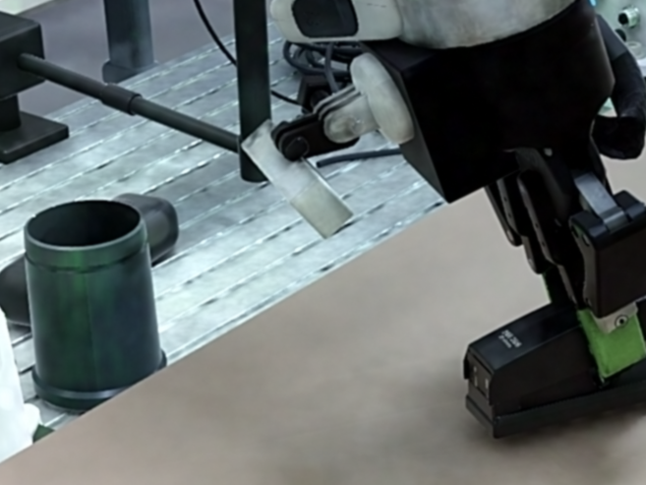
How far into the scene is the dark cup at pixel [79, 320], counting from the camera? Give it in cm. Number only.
132.9
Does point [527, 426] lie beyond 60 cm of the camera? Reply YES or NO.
YES.
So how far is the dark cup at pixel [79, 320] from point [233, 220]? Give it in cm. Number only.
27.6
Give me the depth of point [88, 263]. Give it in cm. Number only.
131.5
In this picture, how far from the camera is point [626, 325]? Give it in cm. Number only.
99.3
